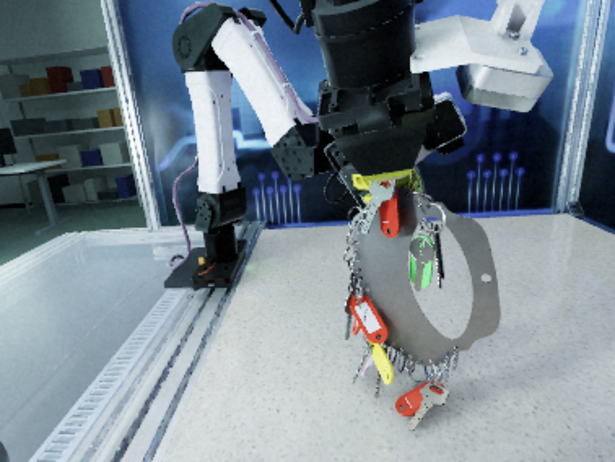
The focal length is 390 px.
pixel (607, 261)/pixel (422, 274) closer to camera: Pixel (422, 274).
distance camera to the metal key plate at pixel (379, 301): 15.3 inches.
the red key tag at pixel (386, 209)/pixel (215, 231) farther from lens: Pixel (215, 231).
